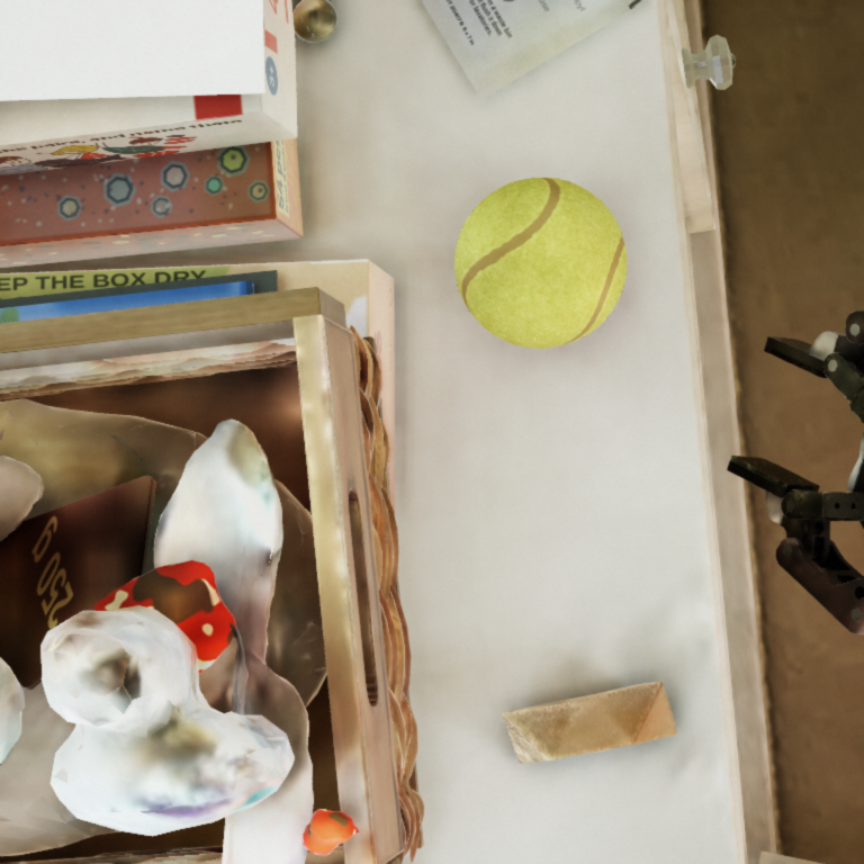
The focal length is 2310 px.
Operator: Verify: width of the yellow green ball > 3cm?
Robot: yes
Operator: Camera distance of the yellow green ball?
Robot: approximately 82.5cm
